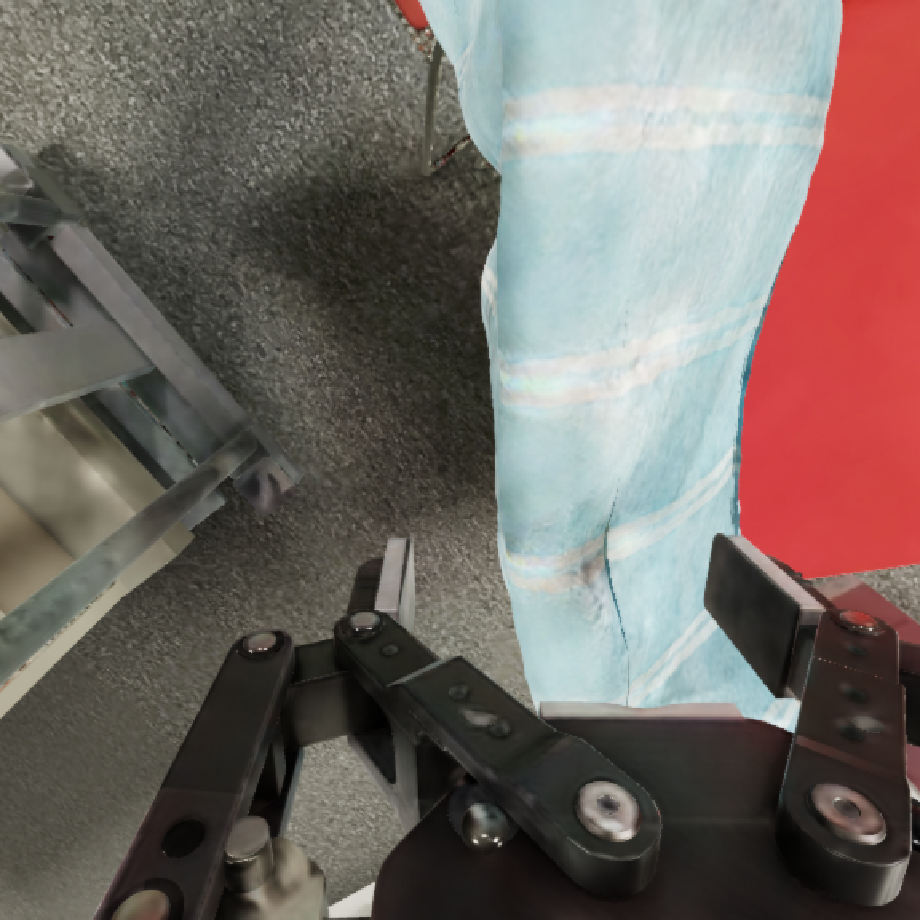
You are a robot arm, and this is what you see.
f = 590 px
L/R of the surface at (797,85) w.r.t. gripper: Right
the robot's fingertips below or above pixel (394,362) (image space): Below
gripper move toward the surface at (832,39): Right 78 mm, then up 139 mm, then forward 50 mm
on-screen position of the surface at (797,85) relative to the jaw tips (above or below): Above
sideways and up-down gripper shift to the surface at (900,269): Right 306 mm, then up 76 mm
